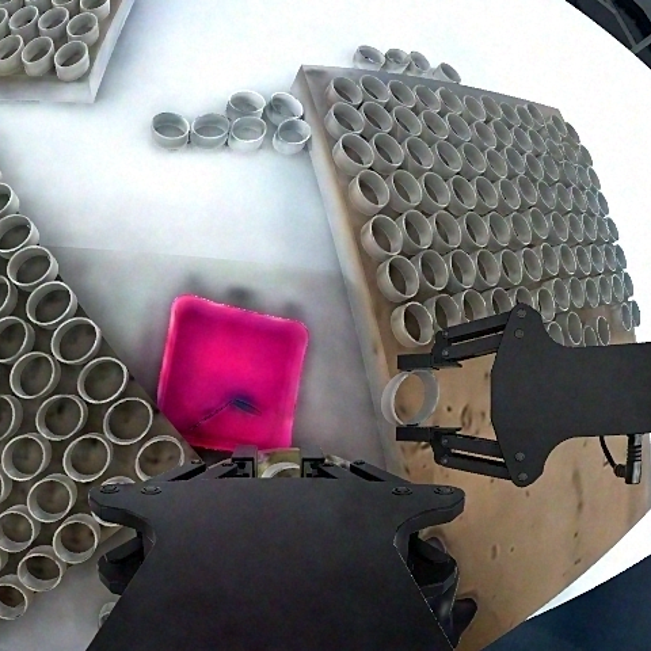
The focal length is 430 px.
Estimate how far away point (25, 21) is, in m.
0.29
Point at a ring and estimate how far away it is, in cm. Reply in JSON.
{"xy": [421, 315], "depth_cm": 32.9}
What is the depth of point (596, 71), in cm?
62.6
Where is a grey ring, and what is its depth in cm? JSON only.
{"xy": [429, 384], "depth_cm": 24.1}
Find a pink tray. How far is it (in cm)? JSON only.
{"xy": [208, 342], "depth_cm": 32.7}
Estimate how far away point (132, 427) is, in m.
0.27
